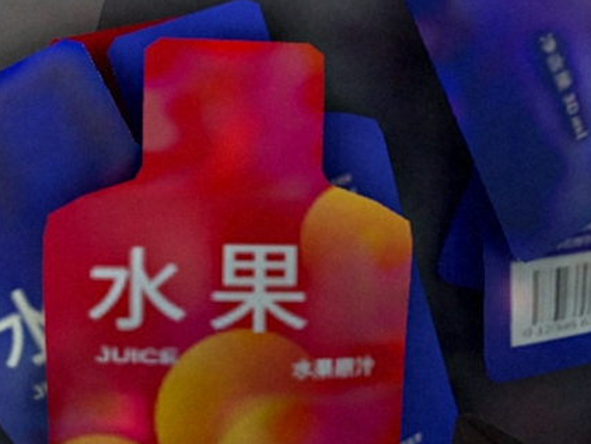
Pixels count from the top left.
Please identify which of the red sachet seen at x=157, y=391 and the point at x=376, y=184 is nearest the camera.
The red sachet seen at x=157, y=391
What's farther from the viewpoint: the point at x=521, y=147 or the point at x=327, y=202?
The point at x=521, y=147
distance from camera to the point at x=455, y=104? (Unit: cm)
13.1 cm
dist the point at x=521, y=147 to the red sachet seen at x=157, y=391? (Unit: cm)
8.9 cm
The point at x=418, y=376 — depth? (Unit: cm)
14.3 cm
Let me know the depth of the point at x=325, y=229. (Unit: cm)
11.4 cm
